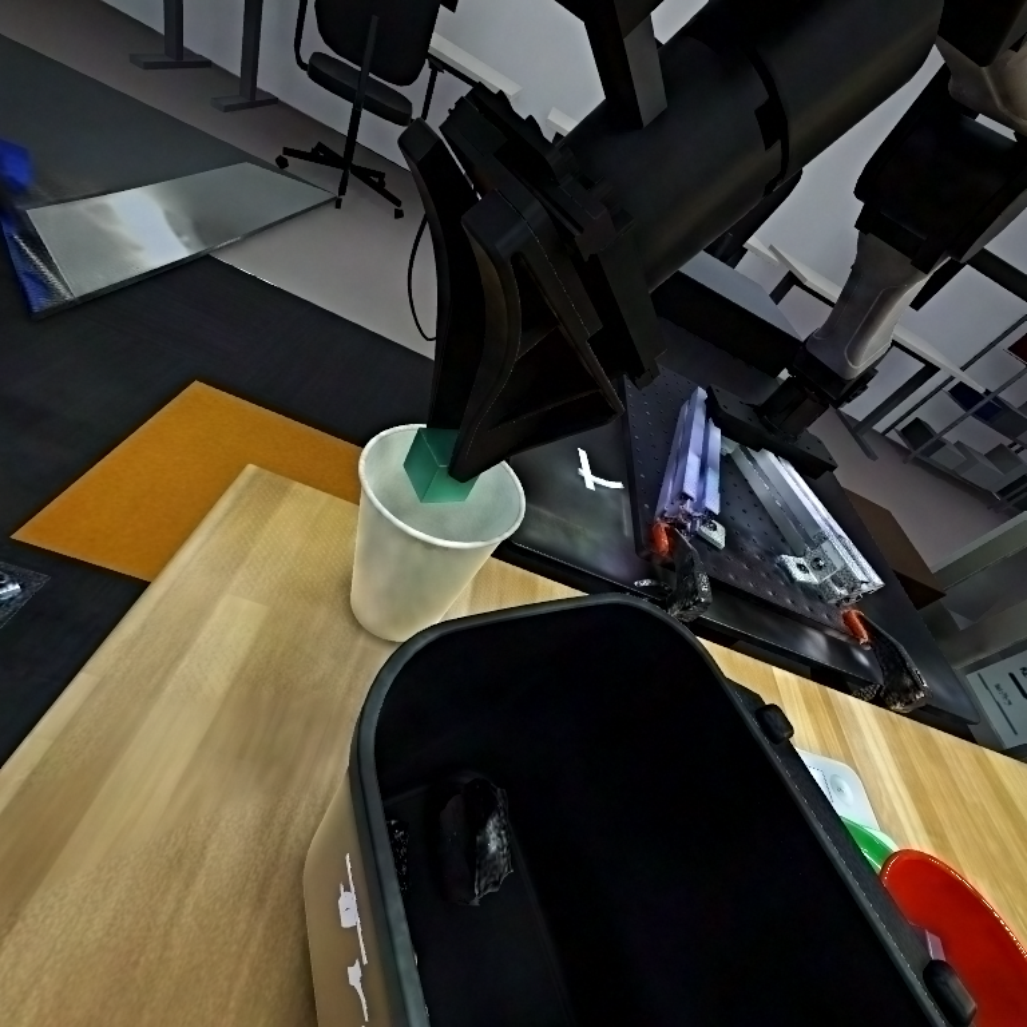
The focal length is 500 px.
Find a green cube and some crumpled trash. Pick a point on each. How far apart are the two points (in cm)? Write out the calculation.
Green cube: pixel (429, 476), depth: about 22.5 cm
Crumpled trash: pixel (468, 863), depth: about 20.9 cm
Difference in the image plane: about 16.5 cm
Depth difference = 22.5 - 20.9 = 1.6 cm
Distance = sqrt(difference in the image plane^2 + depth difference^2) = sqrt(16.5^2 + 1.6^2) = 16.6 cm
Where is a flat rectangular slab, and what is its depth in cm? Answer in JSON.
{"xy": [106, 215], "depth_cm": 150.2}
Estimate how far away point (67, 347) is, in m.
1.24
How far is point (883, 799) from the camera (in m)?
0.41
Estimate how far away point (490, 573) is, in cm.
38.6
